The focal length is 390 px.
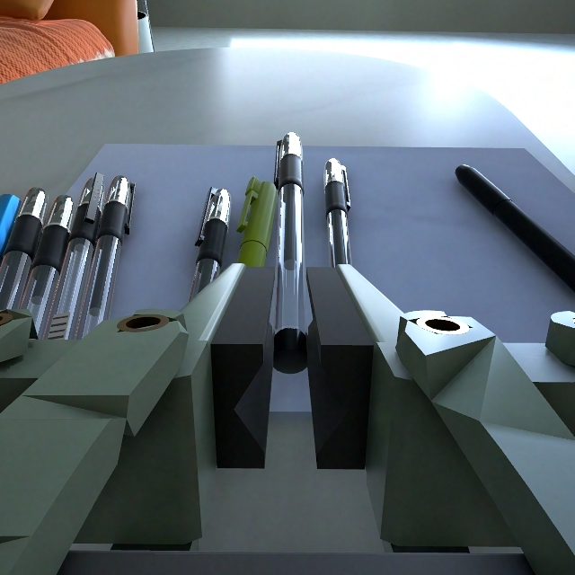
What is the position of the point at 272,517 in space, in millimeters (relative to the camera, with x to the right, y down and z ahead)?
(-4, 58, 99)

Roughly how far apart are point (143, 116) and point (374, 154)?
19.7 cm

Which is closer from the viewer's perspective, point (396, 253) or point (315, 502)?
point (315, 502)

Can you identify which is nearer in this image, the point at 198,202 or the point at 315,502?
the point at 315,502

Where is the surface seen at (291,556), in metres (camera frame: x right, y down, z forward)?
(0.000, 0.016, 0.023)

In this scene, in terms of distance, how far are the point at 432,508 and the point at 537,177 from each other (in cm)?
25.3

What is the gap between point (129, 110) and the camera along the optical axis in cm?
33.7

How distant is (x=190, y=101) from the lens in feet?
1.177

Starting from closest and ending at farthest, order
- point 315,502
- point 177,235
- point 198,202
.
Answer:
point 315,502 < point 177,235 < point 198,202

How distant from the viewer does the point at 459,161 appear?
0.257 metres

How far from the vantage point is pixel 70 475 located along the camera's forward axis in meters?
0.023

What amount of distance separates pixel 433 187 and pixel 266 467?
18.7 cm

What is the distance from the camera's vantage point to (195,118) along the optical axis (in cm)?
32.4

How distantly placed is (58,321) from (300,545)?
0.341ft

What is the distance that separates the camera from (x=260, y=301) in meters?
0.074

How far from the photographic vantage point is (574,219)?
203mm

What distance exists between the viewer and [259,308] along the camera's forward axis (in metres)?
0.070

